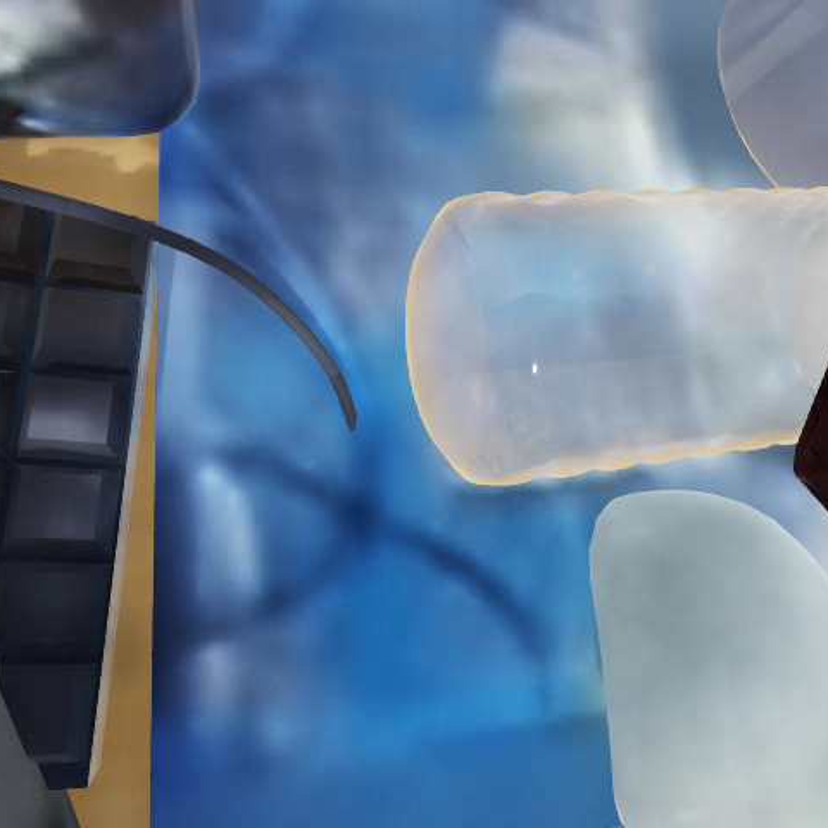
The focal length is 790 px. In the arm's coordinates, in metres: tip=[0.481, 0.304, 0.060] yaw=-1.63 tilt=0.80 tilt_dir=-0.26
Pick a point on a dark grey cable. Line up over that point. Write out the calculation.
Dark grey cable: at (38, 200)
Spot straight below the gripper: (260, 521)
Error right in the image ≈ -0.047 m
Error up in the image ≈ 0.053 m
Image right, in the arm's axes = (cos(yaw), sin(yaw)) = (cos(-1.63), sin(-1.63)) = (-0.059, -0.998)
Image up, in the arm's axes = (-sin(yaw), cos(yaw)) = (0.998, -0.059)
Move = error right × image right + error up × image up = -0.047 × (-0.059, -0.998) + 0.053 × (0.998, -0.059) = (0.056, 0.044) m
Target = tip + move = (0.481, 0.304) + (0.056, 0.044) = (0.537, 0.348) m
Distance to move = √(0.056² + 0.044²) = 0.071 m
Lined up to begin with (within 0.02 m)? 0.071 ≥ 0.02, so no
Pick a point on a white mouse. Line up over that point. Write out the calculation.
White mouse: at (749, 746)
Spot straight below the gripper: (260, 521)
Error right in the image ≈ 0.086 m
Error up in the image ≈ -0.043 m
Image right, in the arm's axes = (cos(yaw), sin(yaw)) = (cos(-1.63), sin(-1.63)) = (-0.059, -0.998)
Image up, in the arm's axes = (-sin(yaw), cos(yaw)) = (0.998, -0.059)
Move = error right × image right + error up × image up = 0.086 × (-0.059, -0.998) + (-0.043) × (0.998, -0.059) = (-0.048, -0.083) m
Target = tip + move = (0.481, 0.304) + (-0.048, -0.083) = (0.433, 0.221) m
Distance to move = √((-0.048)² + (-0.083)²) = 0.096 m
Lined up to begin with (within 0.02 m)? 0.096 ≥ 0.02, so no
